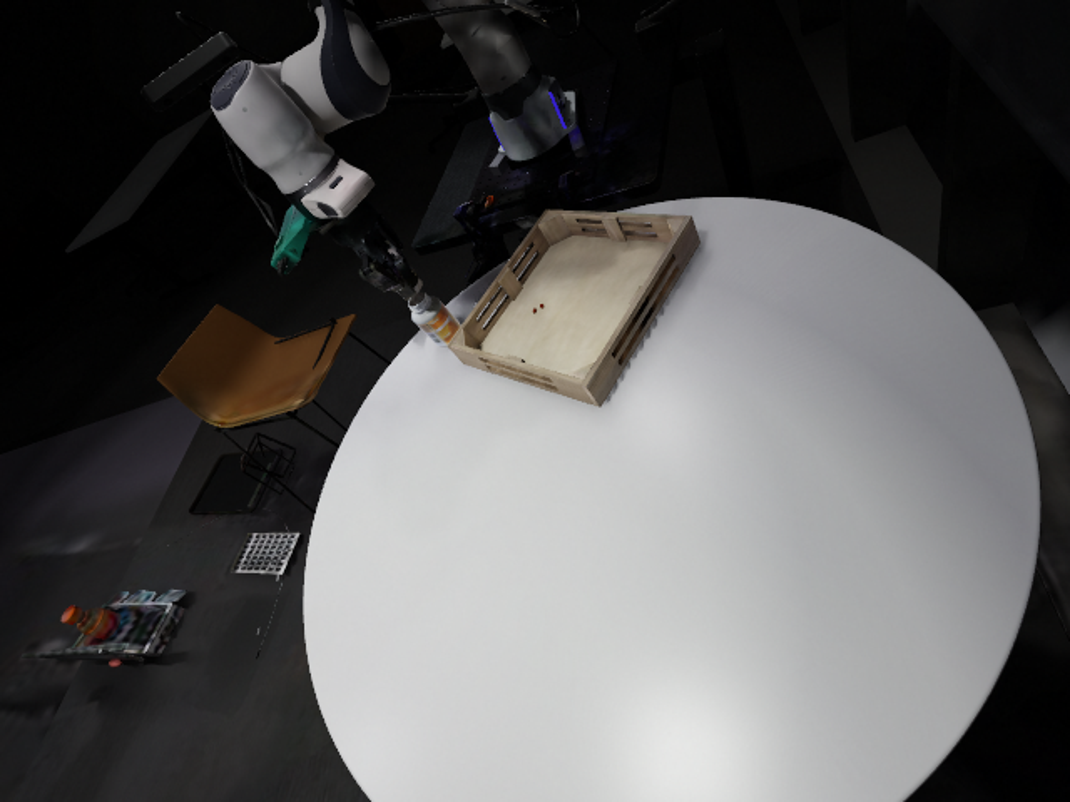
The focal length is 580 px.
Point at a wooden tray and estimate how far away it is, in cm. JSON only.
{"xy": [614, 279], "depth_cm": 88.5}
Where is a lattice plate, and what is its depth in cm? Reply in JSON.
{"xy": [273, 548], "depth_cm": 247.6}
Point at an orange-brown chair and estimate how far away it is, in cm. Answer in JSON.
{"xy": [268, 378], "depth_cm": 194.9}
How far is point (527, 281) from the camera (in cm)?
98.6
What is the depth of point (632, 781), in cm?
51.5
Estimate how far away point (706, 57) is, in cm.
128.5
